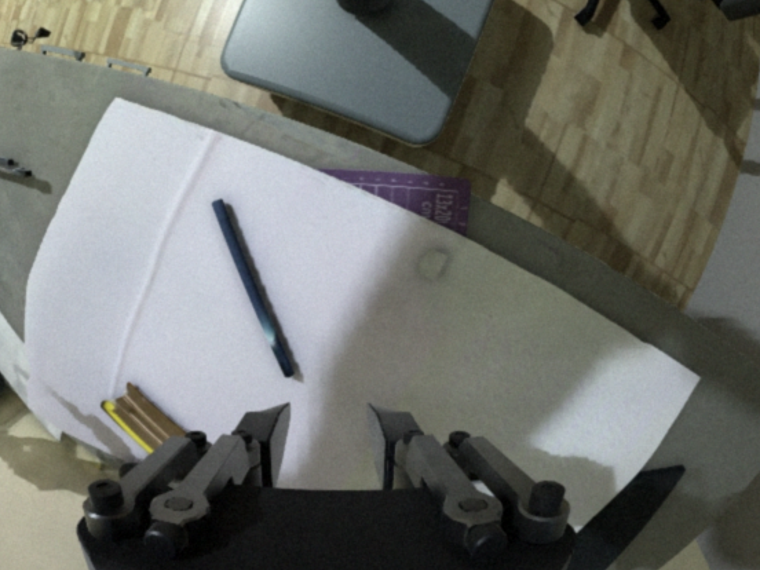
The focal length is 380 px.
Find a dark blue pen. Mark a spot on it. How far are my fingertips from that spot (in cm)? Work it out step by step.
Where the fingertips would meet: pixel (328, 409), depth ≈ 16.3 cm
Dark blue pen: pixel (231, 238), depth ≈ 25.2 cm
Forward = object depth - fingertip depth = 25.2 - 16.3 = 8.9 cm
Right of the fingertips ≈ -6.7 cm
Down from the fingertips ≈ -8.2 cm
Straight-line distance = √(forward² + right² + down²) = √(8.9² + (-6.7)² + (-8.2)²) = 13.8 cm
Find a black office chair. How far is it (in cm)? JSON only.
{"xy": [658, 19], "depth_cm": 69.8}
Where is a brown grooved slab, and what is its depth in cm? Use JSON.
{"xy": [131, 412], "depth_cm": 33.2}
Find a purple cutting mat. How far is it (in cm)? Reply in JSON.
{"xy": [431, 189], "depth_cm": 22.9}
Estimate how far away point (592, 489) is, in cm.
25.3
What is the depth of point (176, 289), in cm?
28.4
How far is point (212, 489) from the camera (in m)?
0.06
